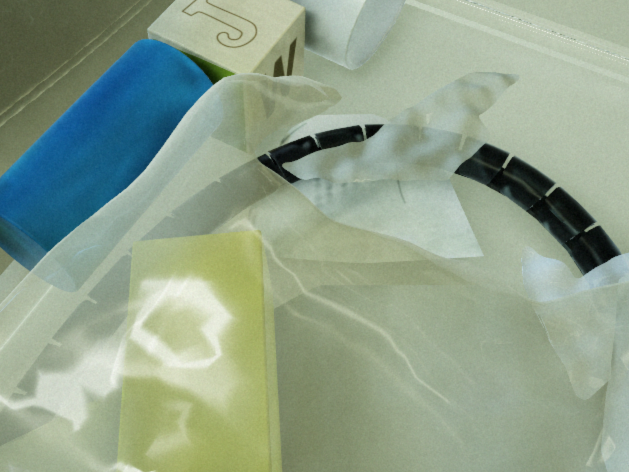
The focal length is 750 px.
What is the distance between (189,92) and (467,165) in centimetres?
7.5

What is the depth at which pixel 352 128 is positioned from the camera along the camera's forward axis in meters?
0.201

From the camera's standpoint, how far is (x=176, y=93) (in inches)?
6.84

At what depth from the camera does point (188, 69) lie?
0.176m

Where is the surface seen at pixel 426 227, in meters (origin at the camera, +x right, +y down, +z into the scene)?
(0.029, -0.002, 0.190)

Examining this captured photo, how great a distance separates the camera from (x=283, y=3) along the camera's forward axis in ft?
0.642

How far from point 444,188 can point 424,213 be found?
0.011m

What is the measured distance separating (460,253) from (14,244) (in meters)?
0.104

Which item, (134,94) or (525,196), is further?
(525,196)

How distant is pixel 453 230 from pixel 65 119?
0.097 m

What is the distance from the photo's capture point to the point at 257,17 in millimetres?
192

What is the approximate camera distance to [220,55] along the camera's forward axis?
18.5cm

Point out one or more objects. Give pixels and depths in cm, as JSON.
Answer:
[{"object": "black curved band", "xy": [584, 244], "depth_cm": 18.7}]

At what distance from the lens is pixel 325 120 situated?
0.213 meters

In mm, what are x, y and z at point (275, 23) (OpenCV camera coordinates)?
(-10, -55, 192)

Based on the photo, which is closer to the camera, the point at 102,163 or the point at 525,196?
the point at 102,163

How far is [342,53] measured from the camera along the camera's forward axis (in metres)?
0.206
